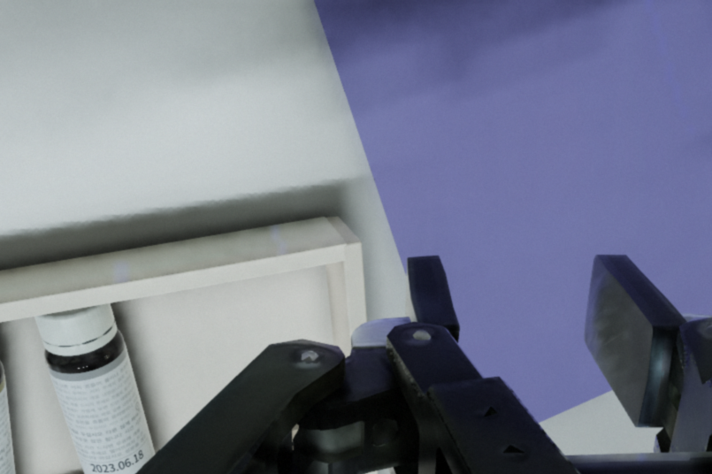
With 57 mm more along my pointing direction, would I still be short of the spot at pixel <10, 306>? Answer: No.
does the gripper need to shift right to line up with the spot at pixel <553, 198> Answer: Yes.
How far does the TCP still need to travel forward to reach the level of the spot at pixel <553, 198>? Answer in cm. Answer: 10.3 cm.
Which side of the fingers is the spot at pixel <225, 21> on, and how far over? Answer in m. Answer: Left 0.070 m.
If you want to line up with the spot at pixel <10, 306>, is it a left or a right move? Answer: Left.
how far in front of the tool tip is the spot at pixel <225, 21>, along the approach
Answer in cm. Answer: 7.1 cm.
